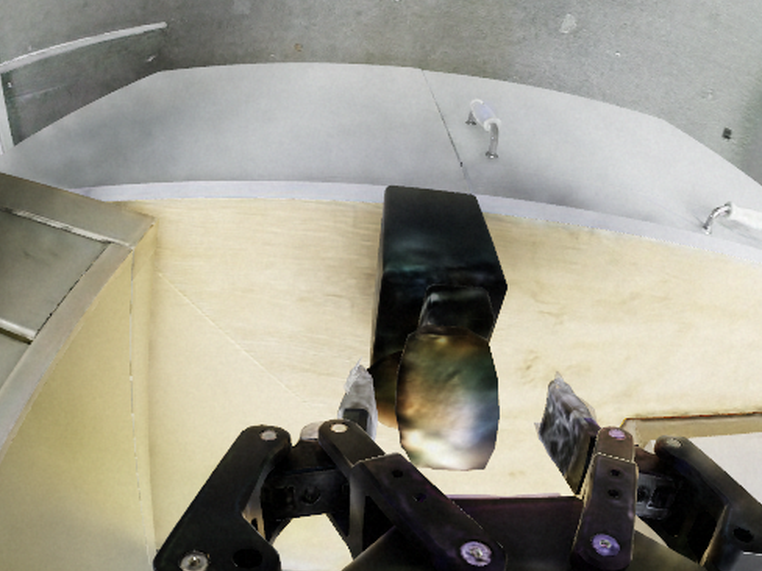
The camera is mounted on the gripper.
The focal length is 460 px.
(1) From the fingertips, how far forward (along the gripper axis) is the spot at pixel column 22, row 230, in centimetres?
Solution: 6.2 centimetres.
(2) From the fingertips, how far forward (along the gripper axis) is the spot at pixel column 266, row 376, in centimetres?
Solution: 18.1 centimetres.
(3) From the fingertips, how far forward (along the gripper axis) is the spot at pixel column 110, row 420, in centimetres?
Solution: 9.2 centimetres.
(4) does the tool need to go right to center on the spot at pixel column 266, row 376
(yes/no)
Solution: No.
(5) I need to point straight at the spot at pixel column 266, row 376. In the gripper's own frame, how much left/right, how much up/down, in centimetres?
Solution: Left: 12.4 centimetres / down: 6.8 centimetres.
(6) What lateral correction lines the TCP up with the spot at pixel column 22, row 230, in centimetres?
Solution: Left: 24.6 centimetres.
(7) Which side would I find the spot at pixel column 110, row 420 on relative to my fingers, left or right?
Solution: Left.
